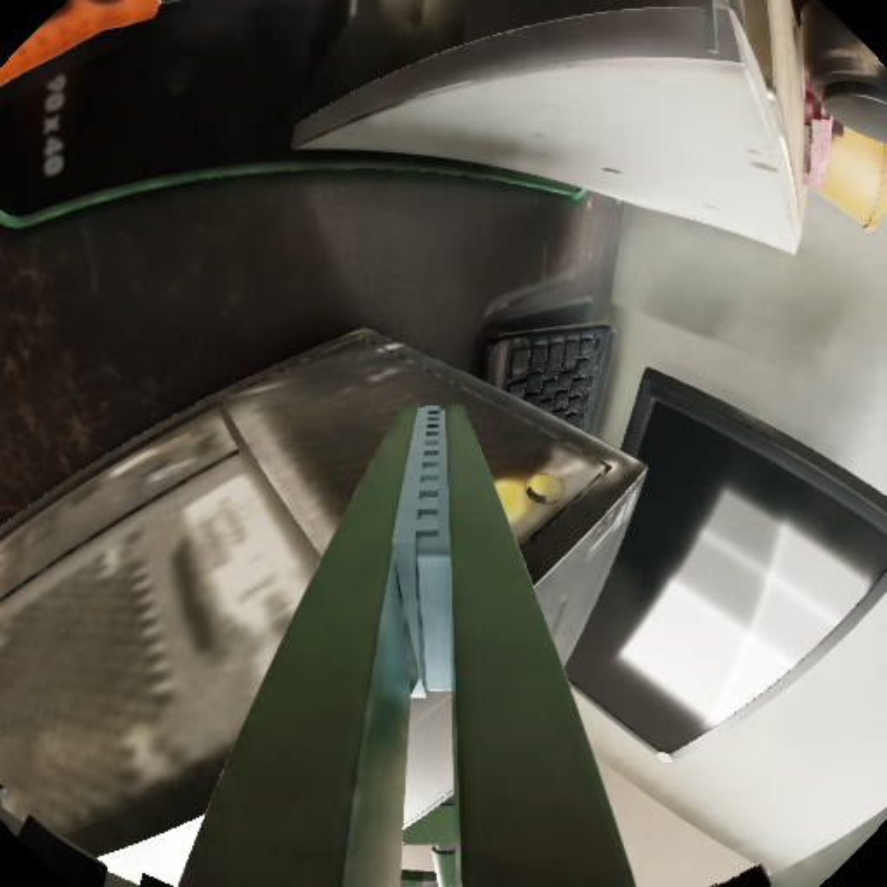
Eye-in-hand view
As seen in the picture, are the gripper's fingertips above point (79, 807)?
Yes.
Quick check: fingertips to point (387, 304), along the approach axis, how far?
16.5 cm.
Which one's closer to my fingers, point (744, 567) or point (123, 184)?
Point (123, 184).
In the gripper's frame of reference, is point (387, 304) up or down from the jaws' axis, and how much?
3.1 cm up.
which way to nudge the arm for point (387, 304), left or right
Left.
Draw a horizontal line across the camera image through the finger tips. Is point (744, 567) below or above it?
Below.
